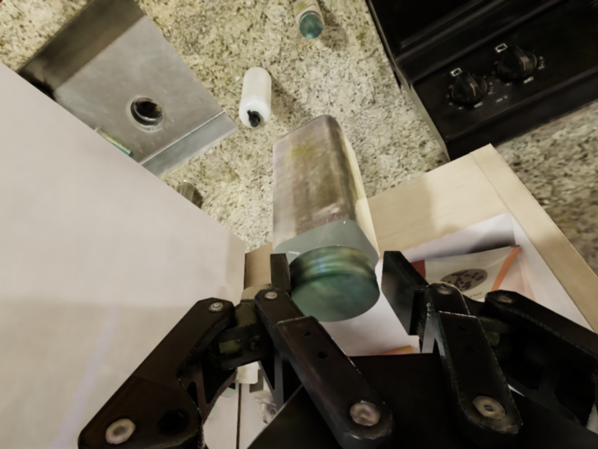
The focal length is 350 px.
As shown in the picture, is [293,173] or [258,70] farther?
[258,70]

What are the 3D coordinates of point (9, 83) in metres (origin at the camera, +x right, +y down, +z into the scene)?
(-0.176, -0.085, 0.207)

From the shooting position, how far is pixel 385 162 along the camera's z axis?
2.439 ft

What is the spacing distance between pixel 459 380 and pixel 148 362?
7.4 centimetres

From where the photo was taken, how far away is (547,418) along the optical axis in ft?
0.254

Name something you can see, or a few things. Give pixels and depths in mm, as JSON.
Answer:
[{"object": "soap dispenser", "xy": [254, 93], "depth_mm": 687}, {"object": "jar", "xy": [327, 214], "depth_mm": 164}, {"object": "range knob", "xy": [511, 69], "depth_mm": 550}]

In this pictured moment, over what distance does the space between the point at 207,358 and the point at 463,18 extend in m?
0.814

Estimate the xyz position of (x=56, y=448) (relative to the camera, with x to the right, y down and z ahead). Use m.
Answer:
(-0.105, 0.097, 0.148)

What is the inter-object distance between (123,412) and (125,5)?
38.90 inches

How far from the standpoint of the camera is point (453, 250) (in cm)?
27.0

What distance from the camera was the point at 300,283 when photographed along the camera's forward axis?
152 millimetres

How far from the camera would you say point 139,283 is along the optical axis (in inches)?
8.69

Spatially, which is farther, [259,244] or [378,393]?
[259,244]

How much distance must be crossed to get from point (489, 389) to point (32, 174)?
23.4cm

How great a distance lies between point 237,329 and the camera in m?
0.111

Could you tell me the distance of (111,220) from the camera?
224mm

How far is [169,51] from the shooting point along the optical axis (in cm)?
88.5
